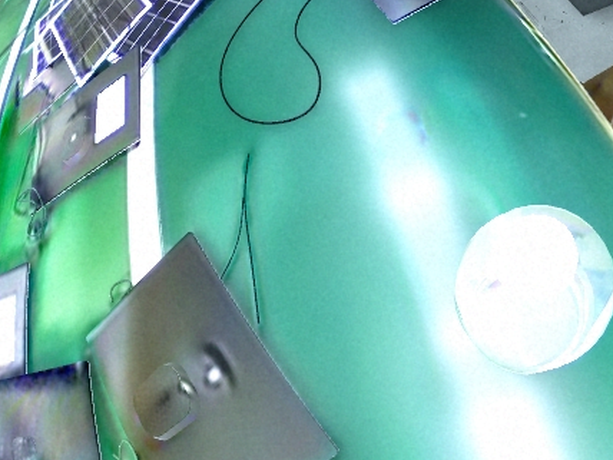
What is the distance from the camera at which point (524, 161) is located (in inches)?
11.94

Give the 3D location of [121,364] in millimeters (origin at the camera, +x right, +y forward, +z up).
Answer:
(-176, 391, -129)

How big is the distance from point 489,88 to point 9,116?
32.94 inches

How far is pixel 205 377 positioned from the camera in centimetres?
35.0

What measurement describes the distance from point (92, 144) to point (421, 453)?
0.51 m

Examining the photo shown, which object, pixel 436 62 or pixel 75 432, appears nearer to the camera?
pixel 436 62

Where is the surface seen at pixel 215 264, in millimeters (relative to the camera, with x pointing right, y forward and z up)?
(-80, 389, -31)

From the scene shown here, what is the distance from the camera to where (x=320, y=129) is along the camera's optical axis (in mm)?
391

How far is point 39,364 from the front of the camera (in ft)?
1.51

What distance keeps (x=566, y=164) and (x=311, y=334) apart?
228 millimetres

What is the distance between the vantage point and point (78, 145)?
1.734 ft

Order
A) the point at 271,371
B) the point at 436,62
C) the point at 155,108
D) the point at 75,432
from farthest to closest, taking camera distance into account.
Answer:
the point at 155,108 → the point at 75,432 → the point at 436,62 → the point at 271,371

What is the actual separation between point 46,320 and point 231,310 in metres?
0.28

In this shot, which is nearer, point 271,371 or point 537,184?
point 537,184

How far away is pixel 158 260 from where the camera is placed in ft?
1.37

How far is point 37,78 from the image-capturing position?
687 mm

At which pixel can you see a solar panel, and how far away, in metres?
(76,35), 0.642 metres

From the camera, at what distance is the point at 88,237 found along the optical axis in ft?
1.60
